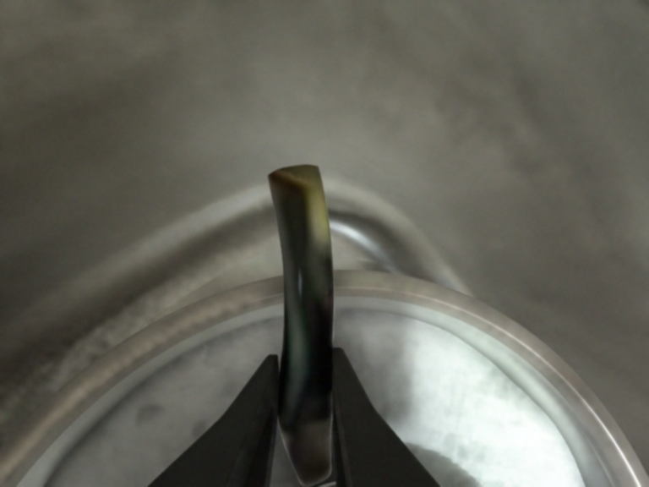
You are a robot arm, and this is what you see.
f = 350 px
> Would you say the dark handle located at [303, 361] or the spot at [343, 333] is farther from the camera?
The spot at [343, 333]
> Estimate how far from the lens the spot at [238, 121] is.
~14.1 cm
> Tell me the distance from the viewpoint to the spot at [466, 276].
~21.8 cm
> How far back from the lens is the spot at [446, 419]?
~15.2 cm
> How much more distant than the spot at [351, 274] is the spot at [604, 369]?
~3.8 cm
